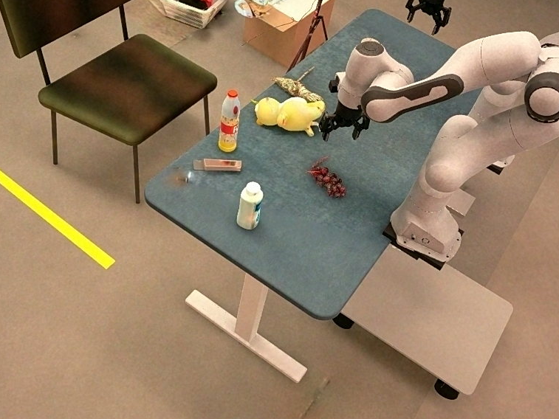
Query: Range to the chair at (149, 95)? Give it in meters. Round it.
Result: 2.6 m.
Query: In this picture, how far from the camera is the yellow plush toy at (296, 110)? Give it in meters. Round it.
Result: 2.0 m.
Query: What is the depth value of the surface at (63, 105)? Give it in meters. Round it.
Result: 2.5 m.
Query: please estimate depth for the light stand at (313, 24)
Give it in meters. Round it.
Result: 2.6 m.
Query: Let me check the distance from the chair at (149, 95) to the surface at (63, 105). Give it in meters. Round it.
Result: 0.4 m.
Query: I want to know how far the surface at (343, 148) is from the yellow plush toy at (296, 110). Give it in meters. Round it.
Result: 0.2 m.
